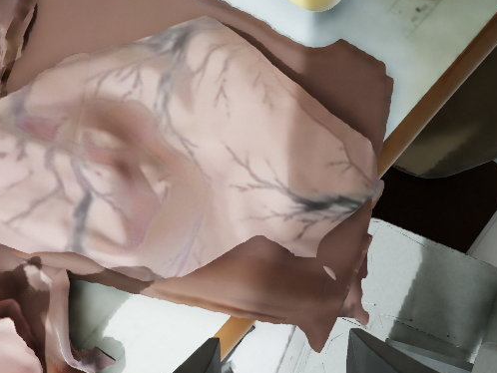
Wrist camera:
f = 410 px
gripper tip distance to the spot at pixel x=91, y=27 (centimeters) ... 21
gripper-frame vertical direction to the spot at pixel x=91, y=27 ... up
